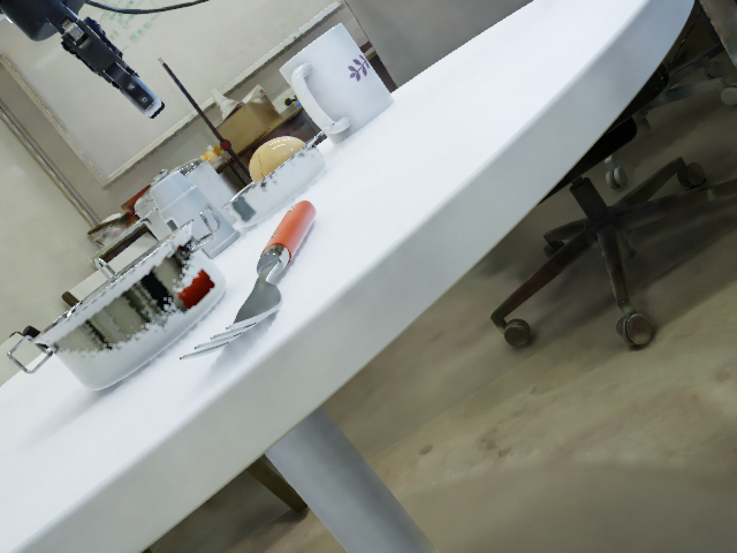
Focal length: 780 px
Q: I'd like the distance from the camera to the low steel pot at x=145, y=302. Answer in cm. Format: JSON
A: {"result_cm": 36.1}
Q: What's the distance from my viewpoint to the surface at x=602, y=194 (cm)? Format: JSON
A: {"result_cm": 250.2}
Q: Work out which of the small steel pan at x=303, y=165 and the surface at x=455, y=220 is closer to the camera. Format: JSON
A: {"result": "surface at x=455, y=220"}
